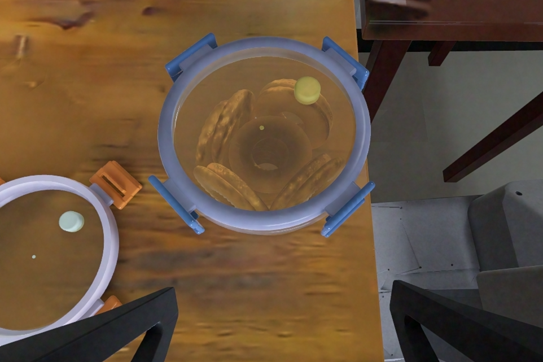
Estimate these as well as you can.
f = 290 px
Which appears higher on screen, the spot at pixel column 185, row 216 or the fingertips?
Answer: the spot at pixel column 185, row 216
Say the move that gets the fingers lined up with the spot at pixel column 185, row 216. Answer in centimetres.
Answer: left by 5.0 centimeters; up by 2.2 centimeters
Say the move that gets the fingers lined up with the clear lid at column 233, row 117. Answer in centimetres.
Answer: left by 2.9 centimeters; up by 6.7 centimeters
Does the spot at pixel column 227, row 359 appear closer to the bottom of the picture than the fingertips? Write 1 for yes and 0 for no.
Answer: 1
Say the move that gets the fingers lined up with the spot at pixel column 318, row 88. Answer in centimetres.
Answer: right by 1.9 centimeters; up by 8.3 centimeters
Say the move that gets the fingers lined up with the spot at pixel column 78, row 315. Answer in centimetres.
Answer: left by 13.7 centimeters; down by 5.6 centimeters
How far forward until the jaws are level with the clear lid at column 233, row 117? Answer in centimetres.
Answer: about 7.2 centimeters
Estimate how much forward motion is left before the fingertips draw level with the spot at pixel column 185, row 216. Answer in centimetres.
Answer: about 3.6 centimeters
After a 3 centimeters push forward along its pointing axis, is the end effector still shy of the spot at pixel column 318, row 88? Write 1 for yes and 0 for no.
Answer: 1
